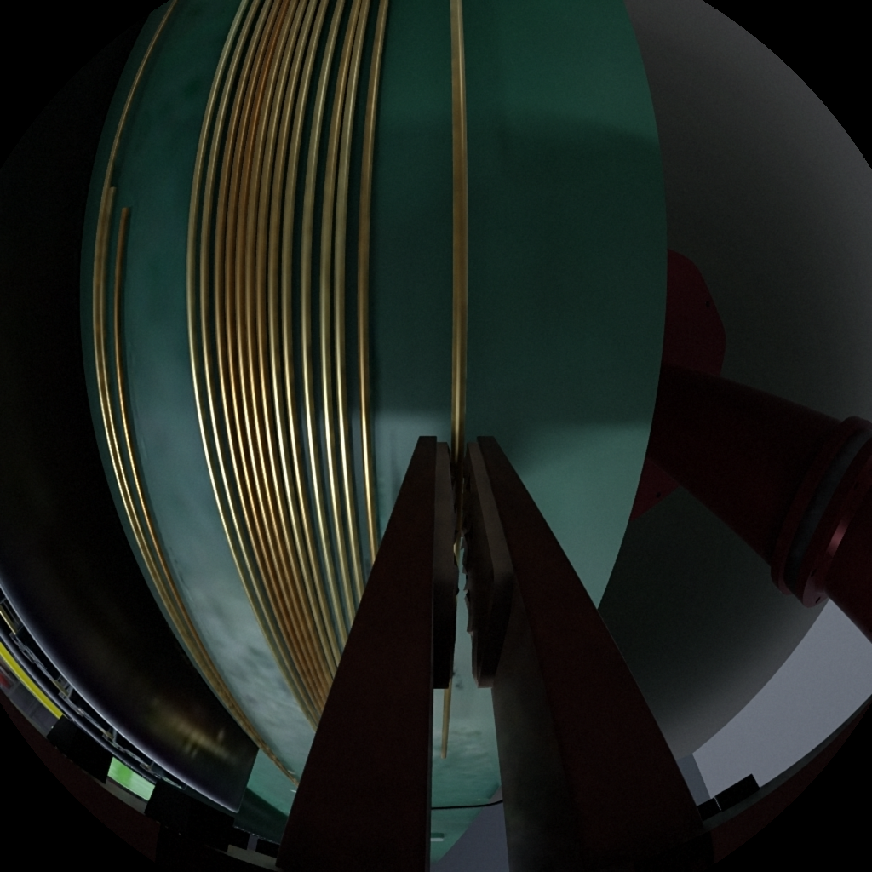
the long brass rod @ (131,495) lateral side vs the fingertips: Left.
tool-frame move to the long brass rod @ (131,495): Left: 11.5 cm, down: 1.7 cm and forward: 1.6 cm.
